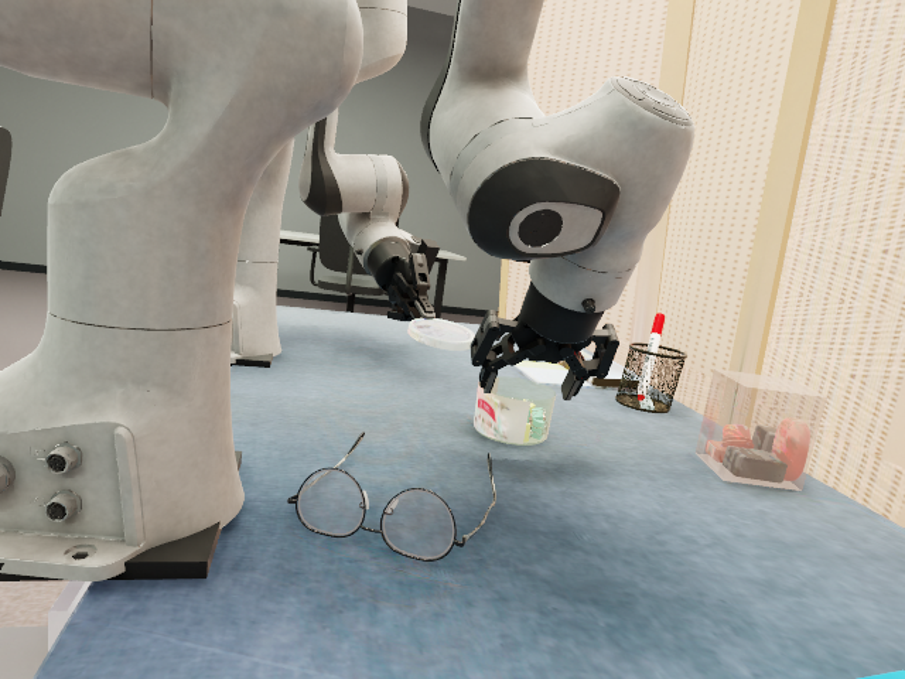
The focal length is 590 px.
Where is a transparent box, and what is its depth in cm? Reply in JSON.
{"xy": [778, 429], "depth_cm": 63.0}
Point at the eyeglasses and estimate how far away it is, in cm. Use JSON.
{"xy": [416, 509], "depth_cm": 41.5}
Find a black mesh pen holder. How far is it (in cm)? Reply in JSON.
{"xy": [631, 401], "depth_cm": 88.2}
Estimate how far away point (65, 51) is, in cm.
32.1
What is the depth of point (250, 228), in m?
0.82
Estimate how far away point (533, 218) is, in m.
0.41
